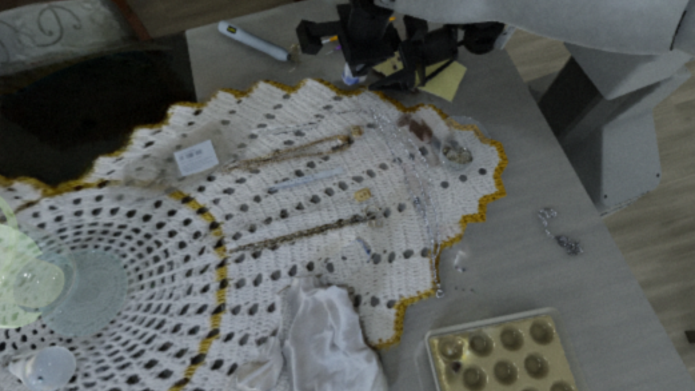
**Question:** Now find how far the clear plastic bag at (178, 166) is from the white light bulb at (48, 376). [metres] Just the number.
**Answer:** 0.378

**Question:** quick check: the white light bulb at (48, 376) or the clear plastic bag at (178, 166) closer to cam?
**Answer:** white light bulb

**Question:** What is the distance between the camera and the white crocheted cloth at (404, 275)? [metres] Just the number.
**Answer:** 0.644

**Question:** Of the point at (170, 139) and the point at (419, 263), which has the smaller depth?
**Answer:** point at (419, 263)

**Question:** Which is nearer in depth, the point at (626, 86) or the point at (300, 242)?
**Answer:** point at (300, 242)

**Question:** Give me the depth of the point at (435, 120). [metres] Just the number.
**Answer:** 0.751

